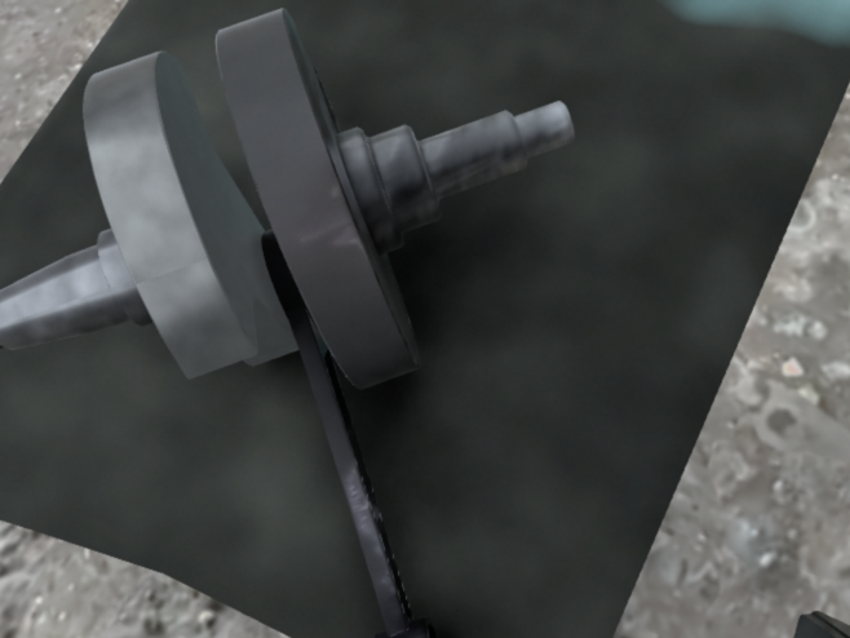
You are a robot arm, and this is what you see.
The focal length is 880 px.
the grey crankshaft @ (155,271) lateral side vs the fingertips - Left.
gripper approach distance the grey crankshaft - 7.9 cm.
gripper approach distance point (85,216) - 18.8 cm.
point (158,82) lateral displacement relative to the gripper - 7.8 cm left.
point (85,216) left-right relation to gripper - Left.
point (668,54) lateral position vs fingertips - 6.0 cm right.
